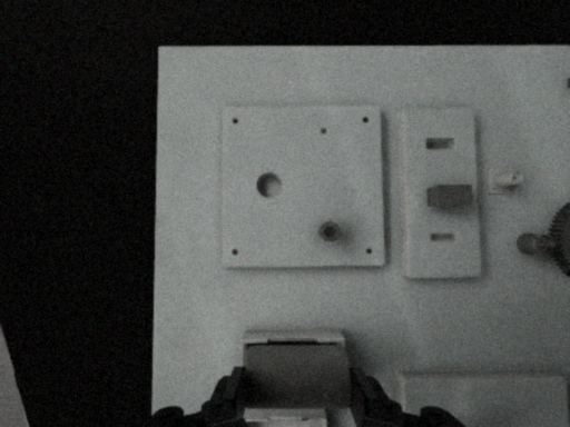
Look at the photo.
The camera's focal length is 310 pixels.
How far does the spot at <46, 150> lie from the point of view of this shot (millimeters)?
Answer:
228 mm
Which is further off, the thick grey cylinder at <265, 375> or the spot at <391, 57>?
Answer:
The spot at <391, 57>
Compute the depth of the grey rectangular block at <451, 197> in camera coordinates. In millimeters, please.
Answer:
197 mm
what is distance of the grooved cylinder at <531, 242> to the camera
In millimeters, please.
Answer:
206 mm
